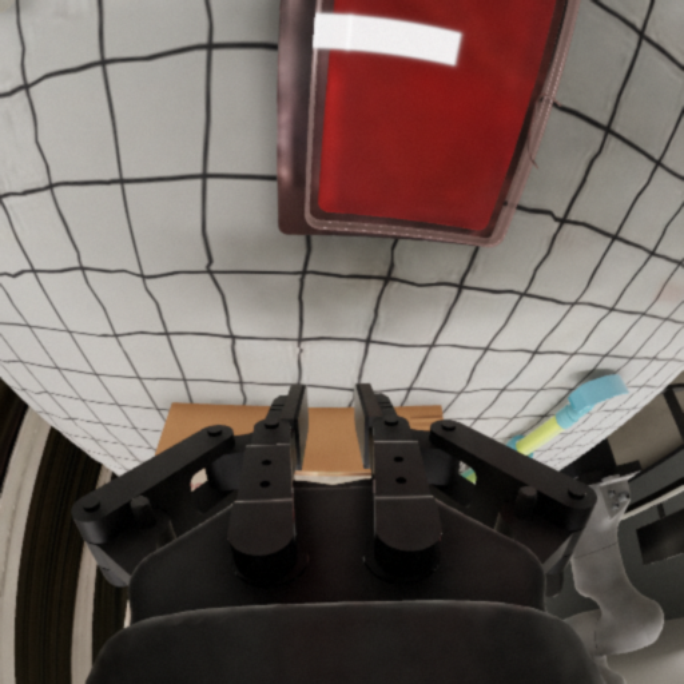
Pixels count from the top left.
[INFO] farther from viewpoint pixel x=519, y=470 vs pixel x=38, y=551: Pixel x=38, y=551
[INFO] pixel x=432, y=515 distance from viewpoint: 0.06 meters
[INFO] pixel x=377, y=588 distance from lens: 0.05 meters
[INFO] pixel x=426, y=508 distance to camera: 0.06 meters
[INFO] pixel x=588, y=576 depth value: 0.46 meters
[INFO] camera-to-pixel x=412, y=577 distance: 0.05 meters
